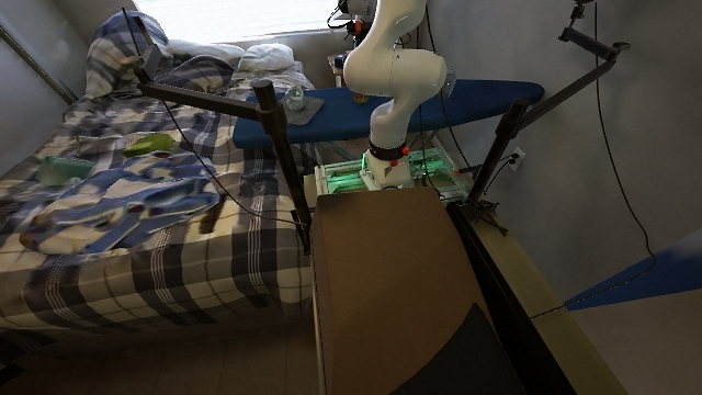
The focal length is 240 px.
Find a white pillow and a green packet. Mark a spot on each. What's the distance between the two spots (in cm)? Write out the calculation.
White pillow: pixel (276, 54), depth ≈ 175.9 cm
Green packet: pixel (163, 139), depth ≈ 113.7 cm
Offset in the image plane ≈ 83.7 cm
Depth offset = 175.9 − 113.7 = 62.2 cm
Distance = √(offset in the image plane² + depth offset²) = √(83.7² + 62.2²) = 104.3 cm
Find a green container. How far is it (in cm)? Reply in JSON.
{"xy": [66, 168], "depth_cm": 104.3}
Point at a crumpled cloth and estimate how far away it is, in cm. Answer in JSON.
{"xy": [295, 97], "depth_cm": 103.3}
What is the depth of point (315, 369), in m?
1.196
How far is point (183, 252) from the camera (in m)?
0.823
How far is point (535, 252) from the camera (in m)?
1.245
